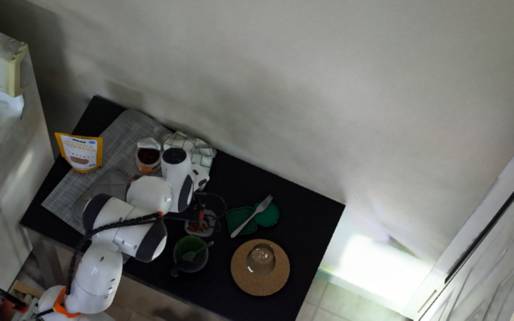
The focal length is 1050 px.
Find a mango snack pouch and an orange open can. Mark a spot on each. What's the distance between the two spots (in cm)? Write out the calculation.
Mango snack pouch: pixel (91, 153), depth ≈ 324.1 cm
Orange open can: pixel (150, 169), depth ≈ 331.4 cm
Offset in the image plane ≈ 18.2 cm
Depth offset = 331.4 - 324.1 = 7.3 cm
Total distance = √(offset in the image plane² + depth offset²) = √(18.2² + 7.3²) = 19.6 cm
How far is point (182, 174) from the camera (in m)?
2.957
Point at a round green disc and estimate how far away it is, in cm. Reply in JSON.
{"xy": [264, 221], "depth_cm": 330.3}
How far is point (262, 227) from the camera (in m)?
3.303
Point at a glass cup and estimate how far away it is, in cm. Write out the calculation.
Pixel: (263, 259)
Edge pixels: (261, 242), (261, 276)
Apparent size = 276 - 242 = 34 px
Actual size ≈ 10.3 cm
Distance from the camera = focal length × actual size / apparent size = 1050 × 10.3 / 34 = 318.1 cm
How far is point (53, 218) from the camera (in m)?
3.263
